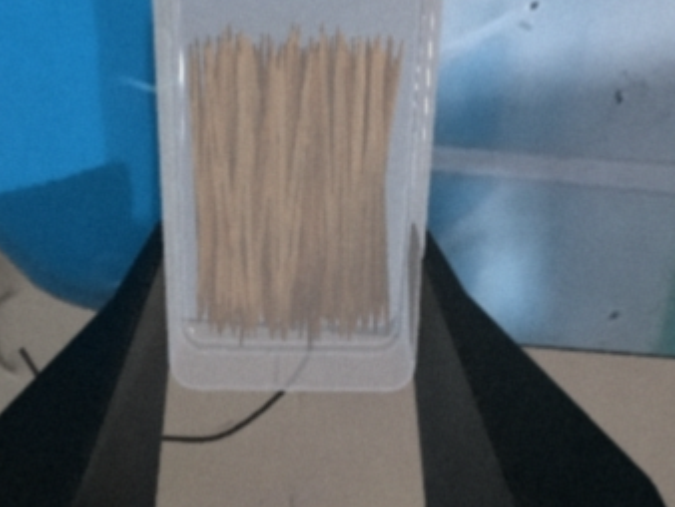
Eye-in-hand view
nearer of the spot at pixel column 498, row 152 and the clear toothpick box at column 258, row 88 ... clear toothpick box at column 258, row 88
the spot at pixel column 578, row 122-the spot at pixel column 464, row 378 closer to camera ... spot at pixel column 464, row 378
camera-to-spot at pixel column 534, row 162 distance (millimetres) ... 205
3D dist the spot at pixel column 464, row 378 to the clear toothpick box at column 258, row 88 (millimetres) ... 65
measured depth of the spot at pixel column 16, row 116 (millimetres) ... 187
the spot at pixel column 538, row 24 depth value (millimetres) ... 192
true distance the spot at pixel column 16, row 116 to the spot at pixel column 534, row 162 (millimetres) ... 149
